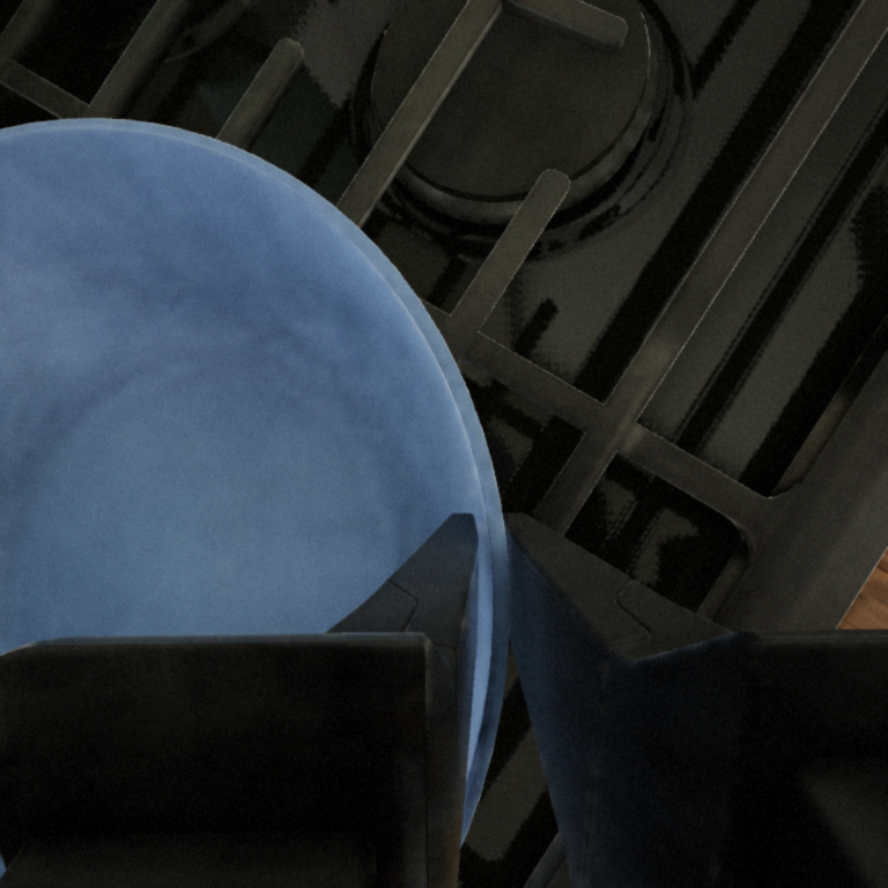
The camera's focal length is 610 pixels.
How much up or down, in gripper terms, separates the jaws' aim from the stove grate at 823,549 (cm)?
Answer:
2.3 down
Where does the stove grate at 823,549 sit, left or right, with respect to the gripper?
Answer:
right
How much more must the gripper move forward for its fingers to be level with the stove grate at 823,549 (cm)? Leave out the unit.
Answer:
3.8
